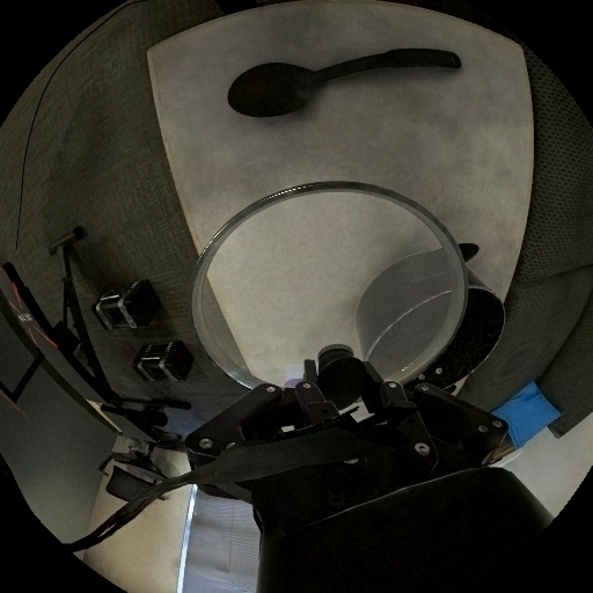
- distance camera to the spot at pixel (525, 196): 231 millimetres.
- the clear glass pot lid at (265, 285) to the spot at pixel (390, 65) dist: 269 millimetres.
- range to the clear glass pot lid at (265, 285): 138 millimetres.
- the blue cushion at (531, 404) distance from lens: 567 millimetres.
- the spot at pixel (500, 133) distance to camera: 185 millimetres.
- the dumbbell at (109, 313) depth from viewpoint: 816 millimetres.
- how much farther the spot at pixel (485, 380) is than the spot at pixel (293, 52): 389 millimetres.
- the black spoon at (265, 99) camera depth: 188 millimetres.
